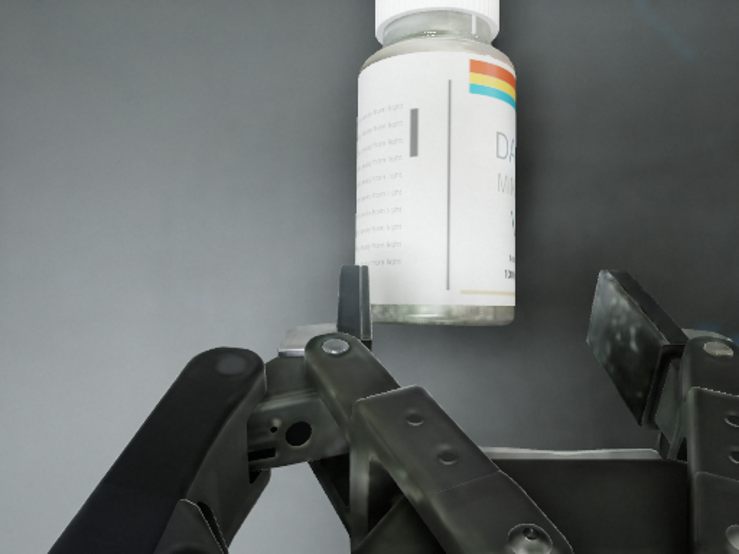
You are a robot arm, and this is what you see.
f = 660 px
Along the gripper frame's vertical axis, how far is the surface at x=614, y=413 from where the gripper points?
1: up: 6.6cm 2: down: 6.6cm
2
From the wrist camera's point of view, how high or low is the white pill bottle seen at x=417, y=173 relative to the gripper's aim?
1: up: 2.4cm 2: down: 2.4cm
1
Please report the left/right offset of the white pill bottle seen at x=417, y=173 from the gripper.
Left: 1.4cm.
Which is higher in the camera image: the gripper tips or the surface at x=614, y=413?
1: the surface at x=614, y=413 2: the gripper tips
2
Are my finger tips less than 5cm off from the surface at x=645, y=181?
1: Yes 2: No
2
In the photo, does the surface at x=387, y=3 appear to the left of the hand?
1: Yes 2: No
1
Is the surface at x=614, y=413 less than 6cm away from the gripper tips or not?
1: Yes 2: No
2
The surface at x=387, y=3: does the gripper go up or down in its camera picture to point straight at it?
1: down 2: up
2
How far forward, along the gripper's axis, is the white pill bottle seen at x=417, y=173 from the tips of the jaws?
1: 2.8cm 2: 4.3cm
1
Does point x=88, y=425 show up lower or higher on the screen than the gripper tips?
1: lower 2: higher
1
